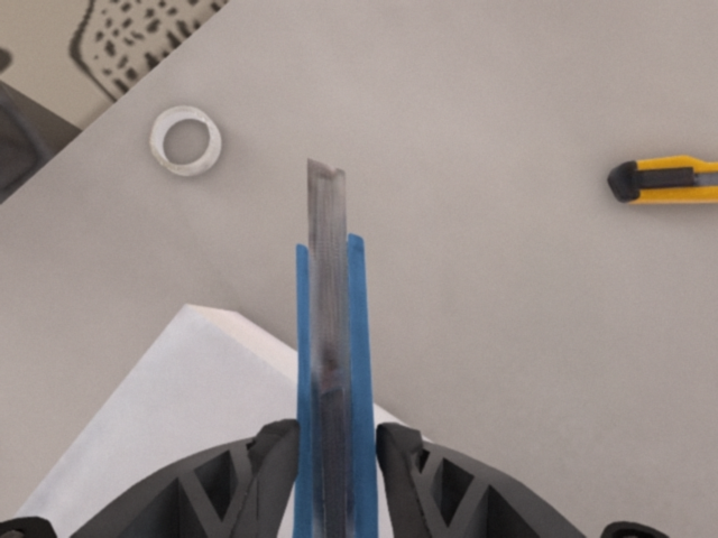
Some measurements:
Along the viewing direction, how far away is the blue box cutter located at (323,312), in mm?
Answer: The camera sees the blue box cutter located at (323,312) at a depth of 111 millimeters.
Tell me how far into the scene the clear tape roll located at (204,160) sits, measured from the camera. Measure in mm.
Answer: The clear tape roll located at (204,160) has a depth from the camera of 296 millimeters.
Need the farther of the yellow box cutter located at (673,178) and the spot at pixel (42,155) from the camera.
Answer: Between the yellow box cutter located at (673,178) and the spot at pixel (42,155), the greater distance from the camera belongs to the spot at pixel (42,155).
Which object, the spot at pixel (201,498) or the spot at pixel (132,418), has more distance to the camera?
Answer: Between the spot at pixel (132,418) and the spot at pixel (201,498), the one that lies farther from the camera is the spot at pixel (132,418).
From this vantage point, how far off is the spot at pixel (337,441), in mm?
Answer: The spot at pixel (337,441) lies at roughly 102 millimeters from the camera.
